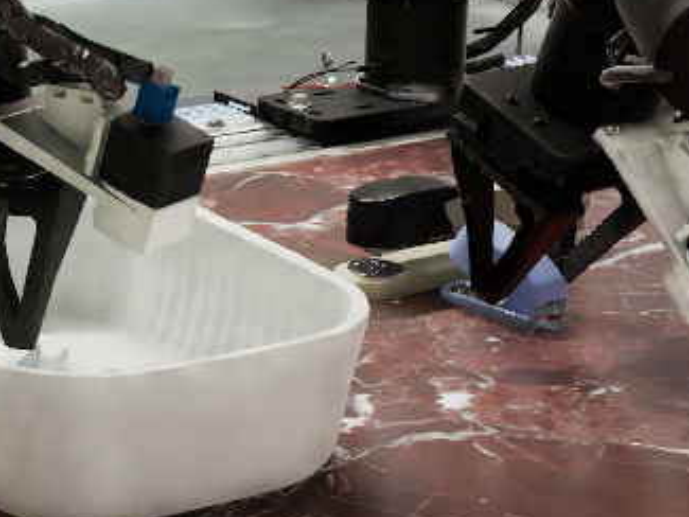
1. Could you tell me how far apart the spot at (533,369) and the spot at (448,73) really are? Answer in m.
0.42
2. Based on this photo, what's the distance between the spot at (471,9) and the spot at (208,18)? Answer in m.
0.21
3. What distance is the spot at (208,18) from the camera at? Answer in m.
1.60
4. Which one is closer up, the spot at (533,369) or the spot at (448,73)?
spot at (533,369)
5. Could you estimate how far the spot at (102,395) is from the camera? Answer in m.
0.70
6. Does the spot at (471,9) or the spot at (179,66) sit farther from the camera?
spot at (471,9)
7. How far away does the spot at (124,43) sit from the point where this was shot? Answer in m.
1.51
